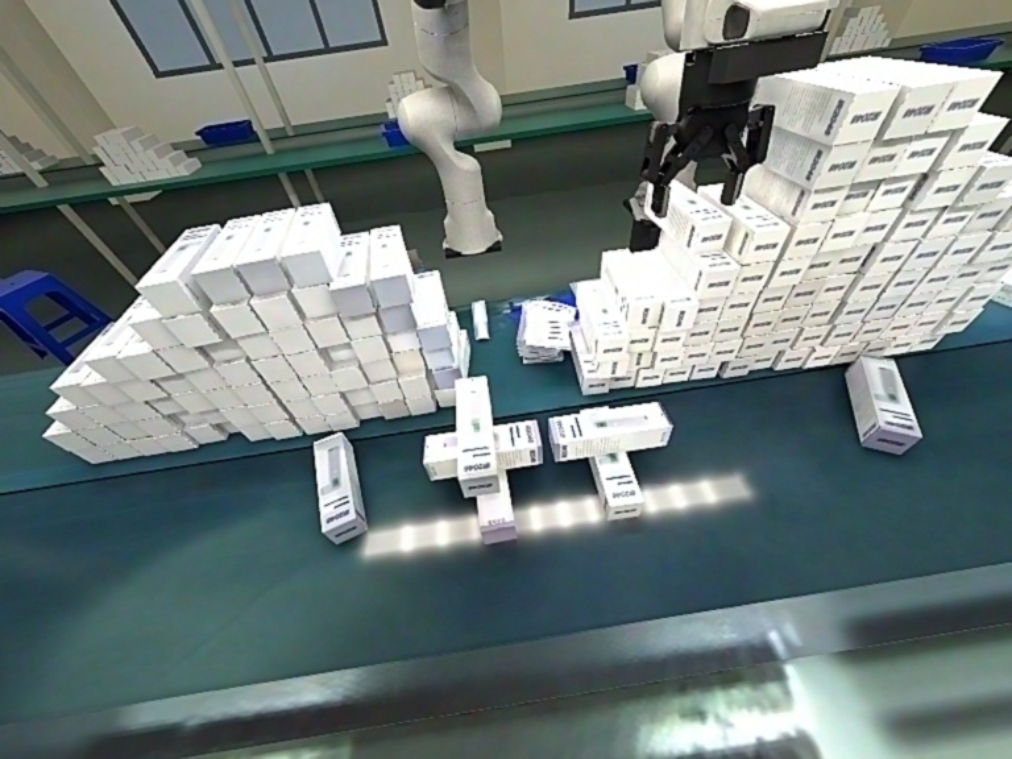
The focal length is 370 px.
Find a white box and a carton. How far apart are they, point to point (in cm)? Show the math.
White box: at (386, 276), depth ~ 49.7 cm
Carton: at (710, 273), depth ~ 51.5 cm
Gap in the image plane ~ 44.9 cm
Depth gap = 51.5 - 49.7 = 1.8 cm
Distance = sqrt(gap in the image plane**2 + depth gap**2) = sqrt(44.9**2 + 1.8**2) = 44.9 cm
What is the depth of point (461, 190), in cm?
98.3
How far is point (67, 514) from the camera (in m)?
0.631
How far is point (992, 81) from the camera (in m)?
0.375
